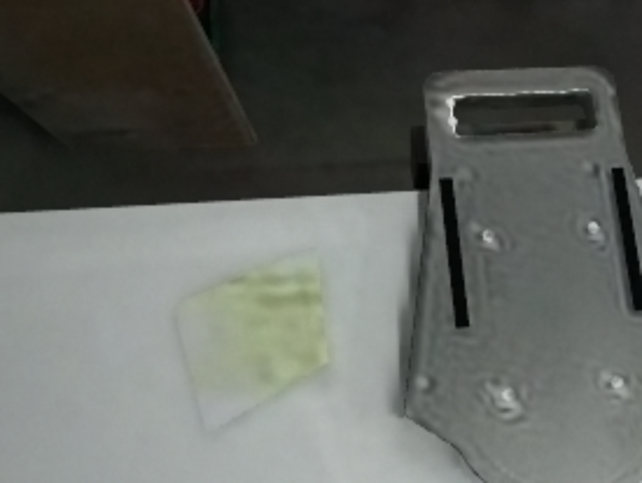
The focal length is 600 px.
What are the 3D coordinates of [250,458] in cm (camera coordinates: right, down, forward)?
(-3.8, 12.8, 35.8)

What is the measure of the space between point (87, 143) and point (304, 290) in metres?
0.81

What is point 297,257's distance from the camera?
38.7 centimetres

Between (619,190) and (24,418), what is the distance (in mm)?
379

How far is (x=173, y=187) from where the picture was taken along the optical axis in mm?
1090

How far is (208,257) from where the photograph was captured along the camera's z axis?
39.7 centimetres

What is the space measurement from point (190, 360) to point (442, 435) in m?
0.15

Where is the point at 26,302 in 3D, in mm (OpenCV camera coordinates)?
(-163, 39, 402)

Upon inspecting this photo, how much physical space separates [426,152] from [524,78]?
8.1 cm

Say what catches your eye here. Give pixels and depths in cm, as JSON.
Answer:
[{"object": "pale yellow square", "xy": [232, 339], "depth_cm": 37.7}, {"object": "grey mounting plate", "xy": [584, 276], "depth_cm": 34.4}]

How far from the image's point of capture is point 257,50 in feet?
3.76

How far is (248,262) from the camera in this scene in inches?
15.46

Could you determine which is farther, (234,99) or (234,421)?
(234,99)

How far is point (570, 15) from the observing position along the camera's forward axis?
110.3 centimetres

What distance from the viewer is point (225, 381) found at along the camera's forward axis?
1.216 feet

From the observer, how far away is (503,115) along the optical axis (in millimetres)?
1061
